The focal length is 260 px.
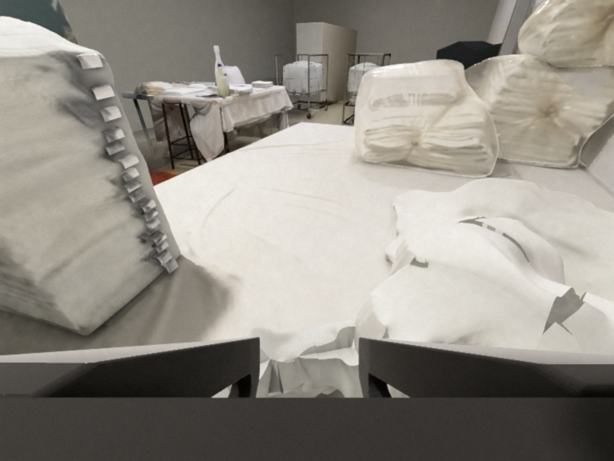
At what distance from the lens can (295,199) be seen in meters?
0.776

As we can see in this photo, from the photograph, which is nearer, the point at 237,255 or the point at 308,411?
the point at 308,411

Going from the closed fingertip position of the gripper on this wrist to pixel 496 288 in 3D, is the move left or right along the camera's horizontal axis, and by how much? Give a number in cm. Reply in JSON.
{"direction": "right", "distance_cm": 13.1}

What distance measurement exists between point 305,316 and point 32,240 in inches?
14.60

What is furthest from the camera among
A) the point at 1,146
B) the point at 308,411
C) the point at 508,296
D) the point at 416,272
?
the point at 1,146

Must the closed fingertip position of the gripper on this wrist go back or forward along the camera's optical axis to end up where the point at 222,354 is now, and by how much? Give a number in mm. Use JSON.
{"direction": "back", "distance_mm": 38}

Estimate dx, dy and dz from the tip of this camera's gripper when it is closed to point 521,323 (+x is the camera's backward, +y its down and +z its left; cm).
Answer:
(-7.7, 1.6, -14.1)

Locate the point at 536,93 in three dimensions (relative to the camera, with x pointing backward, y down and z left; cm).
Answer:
(-91.0, -48.3, -80.7)

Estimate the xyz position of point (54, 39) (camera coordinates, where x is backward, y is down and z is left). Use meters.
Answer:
(-0.322, -0.238, 0.315)

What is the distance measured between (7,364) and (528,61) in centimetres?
129.8

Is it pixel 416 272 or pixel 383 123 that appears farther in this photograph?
pixel 383 123

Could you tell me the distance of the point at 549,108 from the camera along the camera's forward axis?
0.916 meters

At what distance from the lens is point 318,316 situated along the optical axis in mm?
429

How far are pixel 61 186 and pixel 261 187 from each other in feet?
1.821

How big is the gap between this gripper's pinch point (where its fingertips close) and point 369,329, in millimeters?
167

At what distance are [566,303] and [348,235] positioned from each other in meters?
0.419

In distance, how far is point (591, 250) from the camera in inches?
19.03

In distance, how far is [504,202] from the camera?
1.950ft

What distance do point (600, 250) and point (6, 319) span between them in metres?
1.045

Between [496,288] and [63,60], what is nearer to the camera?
[496,288]

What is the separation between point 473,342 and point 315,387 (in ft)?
0.548

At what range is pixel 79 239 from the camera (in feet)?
1.171

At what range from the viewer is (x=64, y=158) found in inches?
12.89

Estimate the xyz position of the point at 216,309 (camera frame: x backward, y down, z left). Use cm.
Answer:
(-44.2, 13.5, 15.5)

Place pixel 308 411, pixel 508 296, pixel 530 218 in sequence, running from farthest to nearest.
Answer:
pixel 530 218, pixel 508 296, pixel 308 411

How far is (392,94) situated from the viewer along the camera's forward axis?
887 mm

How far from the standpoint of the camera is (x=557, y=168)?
97.6cm
